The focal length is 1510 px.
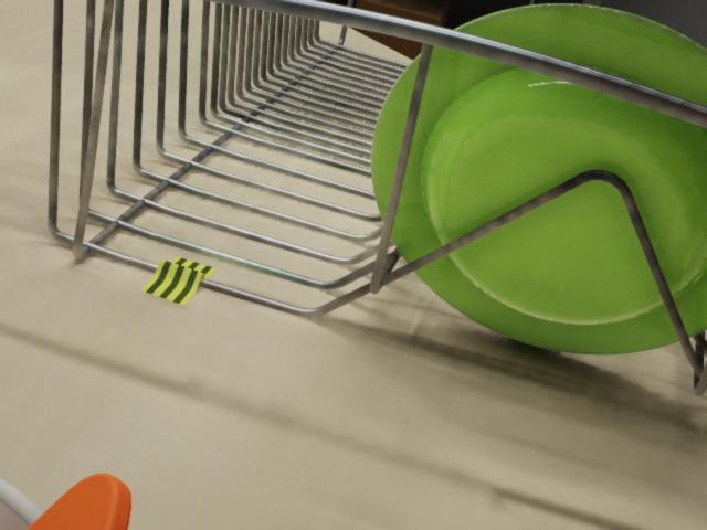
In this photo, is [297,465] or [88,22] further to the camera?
[88,22]

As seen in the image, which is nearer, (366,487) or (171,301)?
(366,487)

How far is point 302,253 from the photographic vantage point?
1.728 ft

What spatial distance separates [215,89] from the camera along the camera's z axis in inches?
25.19

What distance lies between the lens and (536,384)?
47.0 centimetres

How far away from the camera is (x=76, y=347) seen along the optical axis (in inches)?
16.72

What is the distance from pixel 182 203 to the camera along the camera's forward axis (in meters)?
0.548

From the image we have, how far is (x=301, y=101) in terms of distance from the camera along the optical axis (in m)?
0.701

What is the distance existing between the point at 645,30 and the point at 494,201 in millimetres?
68

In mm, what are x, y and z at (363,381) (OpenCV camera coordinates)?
(3, 34, 445)

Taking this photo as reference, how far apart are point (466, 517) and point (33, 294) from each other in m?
0.151

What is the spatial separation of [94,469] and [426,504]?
0.279 ft

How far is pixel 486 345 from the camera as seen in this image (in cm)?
49.0

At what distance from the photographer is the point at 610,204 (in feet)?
1.431

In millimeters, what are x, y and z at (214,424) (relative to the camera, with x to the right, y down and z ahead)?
(-37, 42, 401)

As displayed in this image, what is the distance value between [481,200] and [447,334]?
0.060 meters

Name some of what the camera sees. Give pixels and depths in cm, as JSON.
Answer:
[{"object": "metal dish rack", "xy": [82, 248], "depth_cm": 48.2}]

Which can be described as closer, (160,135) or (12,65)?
(160,135)
